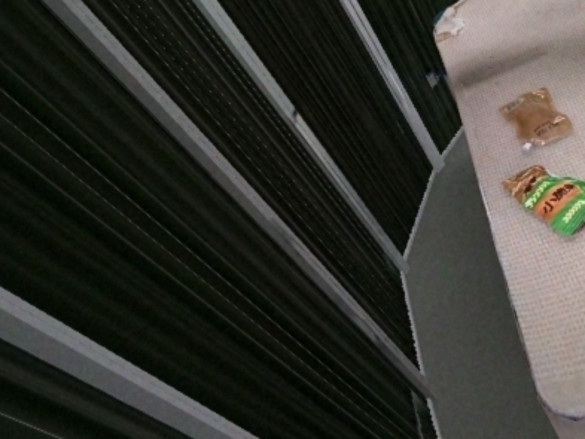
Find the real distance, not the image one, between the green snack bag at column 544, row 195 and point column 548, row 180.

37 millimeters.

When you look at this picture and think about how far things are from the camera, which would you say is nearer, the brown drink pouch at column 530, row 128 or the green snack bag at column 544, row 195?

The green snack bag.

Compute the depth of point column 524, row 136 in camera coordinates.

1054 millimeters.

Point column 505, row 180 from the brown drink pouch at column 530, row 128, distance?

148 millimeters.

